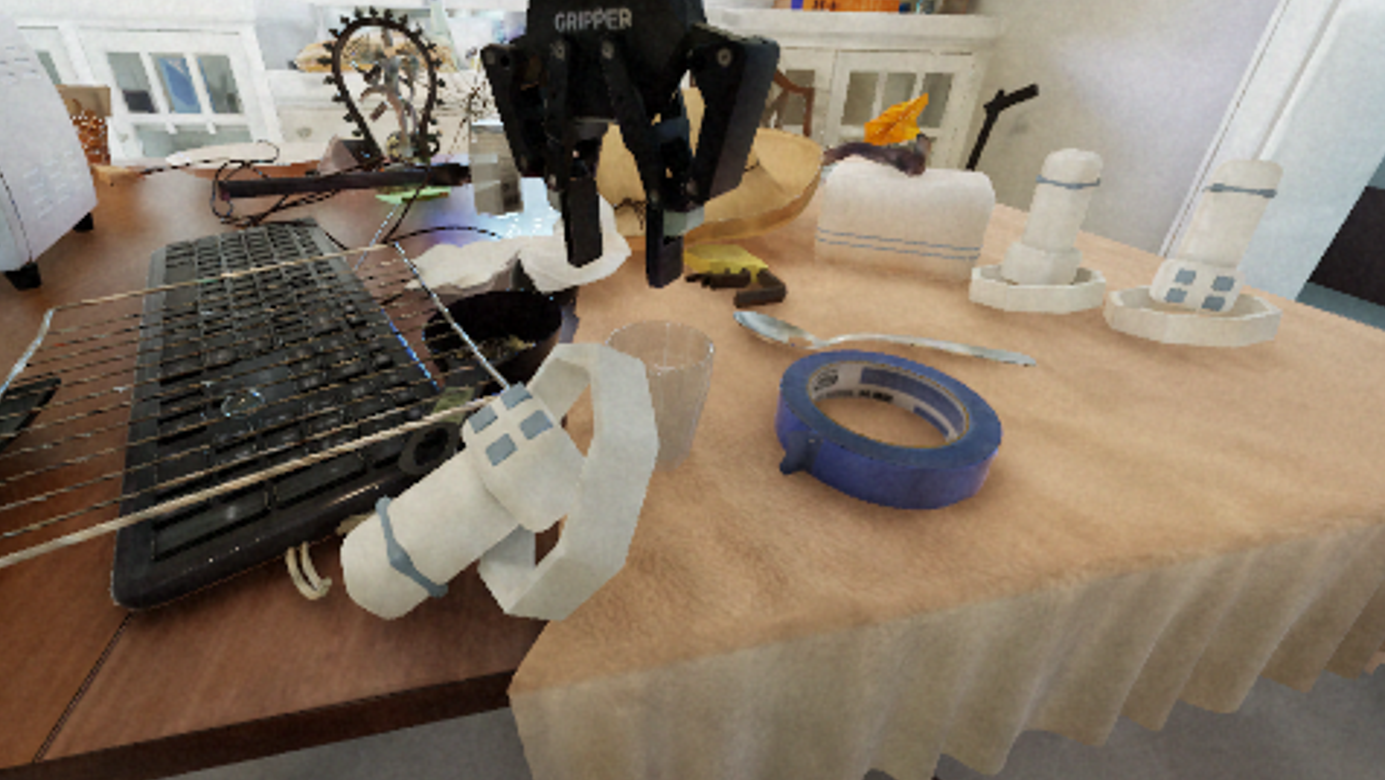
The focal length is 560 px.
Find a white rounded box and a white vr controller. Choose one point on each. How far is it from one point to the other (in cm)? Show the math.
White rounded box: at (906, 202), depth ≈ 48.4 cm
White vr controller: at (487, 516), depth ≈ 19.1 cm
Difference across the image ≈ 33.7 cm
Depth difference = 48.4 - 19.1 = 29.3 cm
Total distance = sqrt(difference across the image^2 + depth difference^2) = sqrt(33.7^2 + 29.3^2) = 44.7 cm
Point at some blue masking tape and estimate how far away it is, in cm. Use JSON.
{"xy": [976, 452], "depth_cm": 25.4}
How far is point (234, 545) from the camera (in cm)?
21.2
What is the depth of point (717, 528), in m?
0.243
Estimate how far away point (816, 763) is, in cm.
24.0
